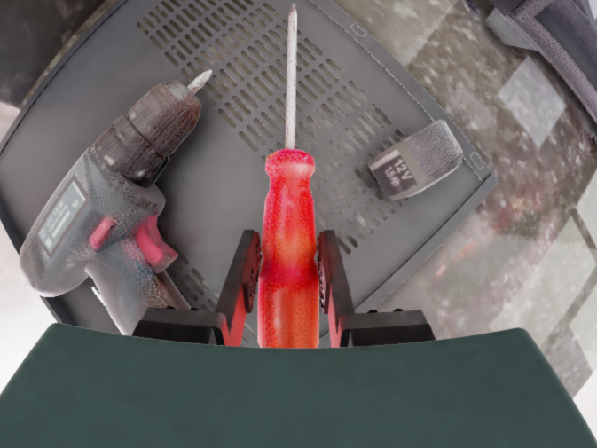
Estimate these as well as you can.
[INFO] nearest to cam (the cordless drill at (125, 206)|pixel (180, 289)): The cordless drill at (125, 206)
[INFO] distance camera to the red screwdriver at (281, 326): 14cm
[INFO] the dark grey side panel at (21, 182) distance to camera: 22cm
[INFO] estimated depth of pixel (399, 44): 21cm
